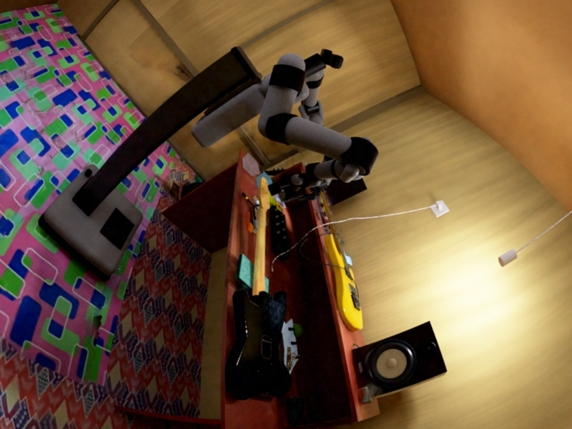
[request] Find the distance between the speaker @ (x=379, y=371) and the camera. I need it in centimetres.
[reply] 71.2
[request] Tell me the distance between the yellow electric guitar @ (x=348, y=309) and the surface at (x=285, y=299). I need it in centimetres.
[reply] 24.6
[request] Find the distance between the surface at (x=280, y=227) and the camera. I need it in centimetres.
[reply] 142.6
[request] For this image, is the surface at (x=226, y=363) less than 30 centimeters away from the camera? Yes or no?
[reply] No.
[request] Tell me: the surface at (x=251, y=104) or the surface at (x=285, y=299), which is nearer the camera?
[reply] surface at (x=251, y=104)
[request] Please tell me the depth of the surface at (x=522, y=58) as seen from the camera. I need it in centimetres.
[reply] 66.0
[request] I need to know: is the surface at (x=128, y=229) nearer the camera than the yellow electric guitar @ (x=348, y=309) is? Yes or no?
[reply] No.
